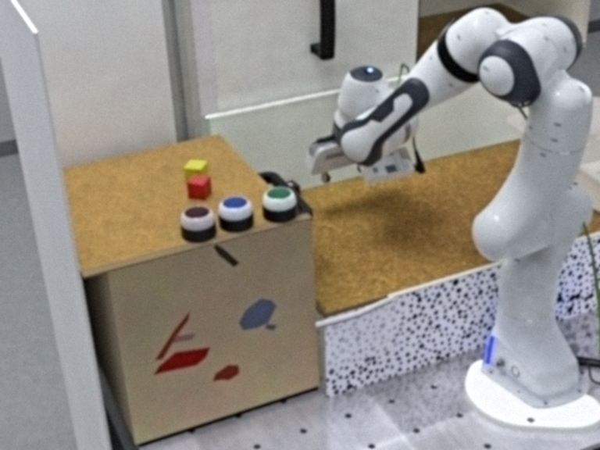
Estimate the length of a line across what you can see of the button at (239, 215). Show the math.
True size ≈ 6.4 cm
Edges: (218, 217), (253, 214)
Apparent size = √((253 − 218)² + (217 − 214)²) = 35 px
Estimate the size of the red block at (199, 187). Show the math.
True size ≈ 4.8 cm
Edges: (186, 187), (211, 187)
Apparent size = 211 − 186 = 25 px
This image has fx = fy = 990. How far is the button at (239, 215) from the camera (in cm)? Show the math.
Depth = focal length × true size ÷ apparent size = 990 × 6.4 ÷ 35 = 181.0 cm
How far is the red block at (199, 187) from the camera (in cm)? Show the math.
Depth = focal length × true size ÷ apparent size = 990 × 4.8 ÷ 25 = 190.1 cm
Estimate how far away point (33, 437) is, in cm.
314.8
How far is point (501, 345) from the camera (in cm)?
196.9
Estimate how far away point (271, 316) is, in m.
1.873
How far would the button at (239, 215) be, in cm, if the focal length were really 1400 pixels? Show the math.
Depth = focal length × true size ÷ apparent size = 1400 × 6.4 ÷ 35 = 256.0 cm
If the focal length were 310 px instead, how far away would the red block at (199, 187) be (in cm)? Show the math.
Depth = focal length × true size ÷ apparent size = 310 × 4.8 ÷ 25 = 59.5 cm
